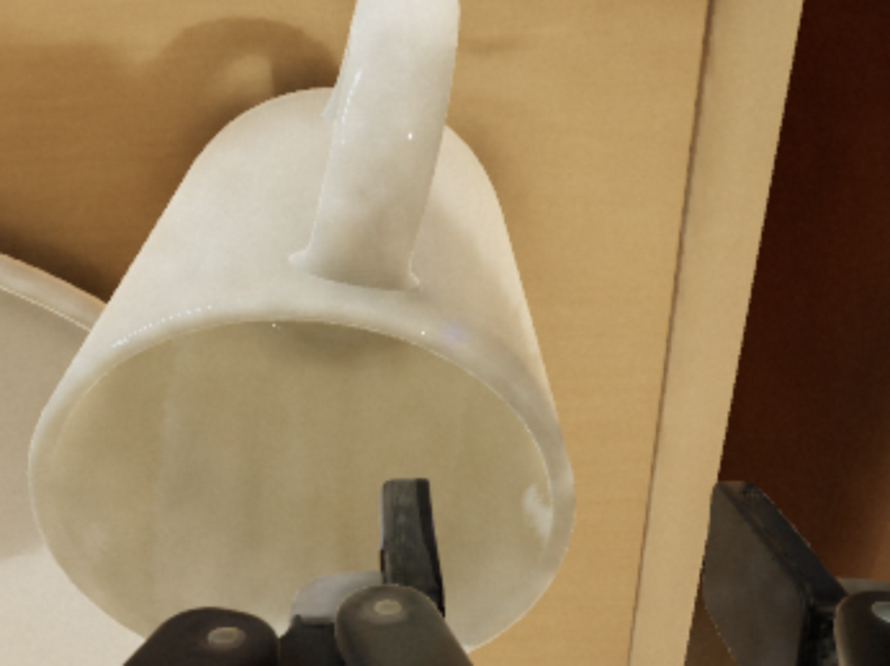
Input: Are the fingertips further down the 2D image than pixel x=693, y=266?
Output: Yes
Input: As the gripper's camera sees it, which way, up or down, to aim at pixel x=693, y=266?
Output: up
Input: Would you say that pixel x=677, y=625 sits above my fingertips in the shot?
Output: No
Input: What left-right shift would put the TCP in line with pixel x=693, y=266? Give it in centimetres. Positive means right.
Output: 4.7
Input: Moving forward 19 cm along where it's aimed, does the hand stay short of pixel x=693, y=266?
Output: No
